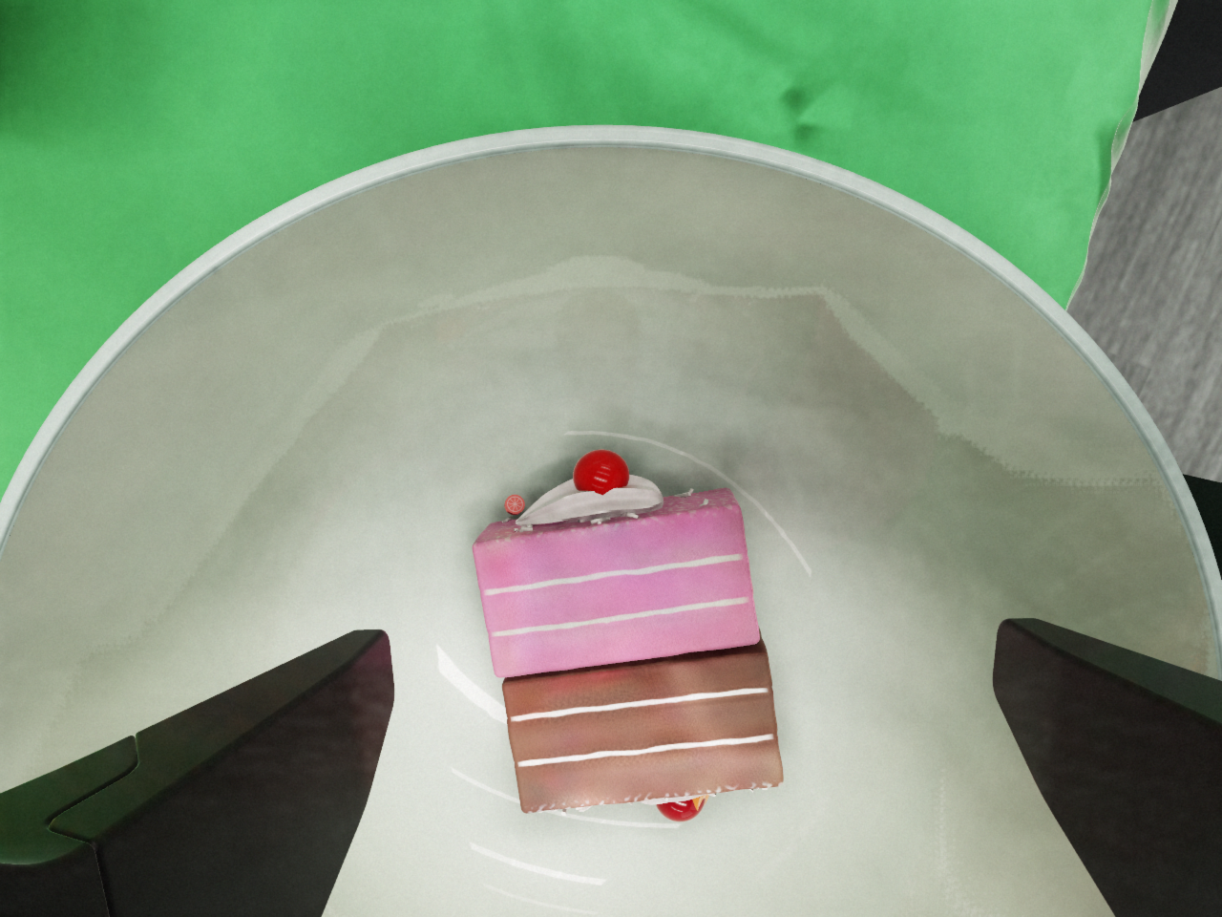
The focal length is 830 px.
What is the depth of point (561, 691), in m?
0.192
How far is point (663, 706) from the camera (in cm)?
19.1
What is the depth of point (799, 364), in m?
0.182
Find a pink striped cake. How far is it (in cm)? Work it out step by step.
Pixel: (601, 557)
Edge pixels: (476, 574), (745, 537)
Size in pixels = √((745 − 476)² + (574 − 537)²) = 272 px
True size ≈ 6.2 cm
Depth = focal length × true size ÷ size in pixels = 830 × 6.2 ÷ 272 = 18.9 cm
